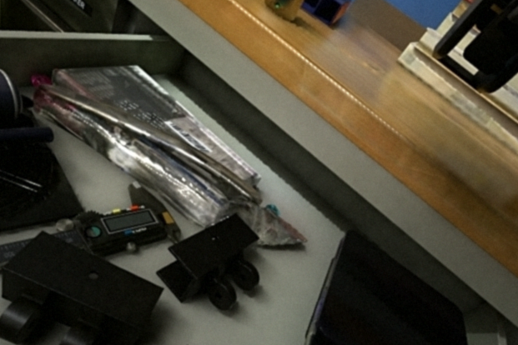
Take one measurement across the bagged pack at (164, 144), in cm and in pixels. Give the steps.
Actual size ≈ 28.7 cm
Edge pixels: (58, 69), (303, 242)
Apparent size = sqrt((303 - 58)^2 + (242 - 69)^2) = 300 px
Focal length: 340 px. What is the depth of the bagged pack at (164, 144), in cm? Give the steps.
Depth = focal length * actual size / apparent size = 340 * 28.7 / 300 = 32.5 cm
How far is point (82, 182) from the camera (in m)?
0.282
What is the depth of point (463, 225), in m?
0.302
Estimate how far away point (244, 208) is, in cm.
31.6
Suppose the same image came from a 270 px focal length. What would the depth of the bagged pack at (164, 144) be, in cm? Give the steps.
Depth = focal length * actual size / apparent size = 270 * 28.7 / 300 = 25.8 cm
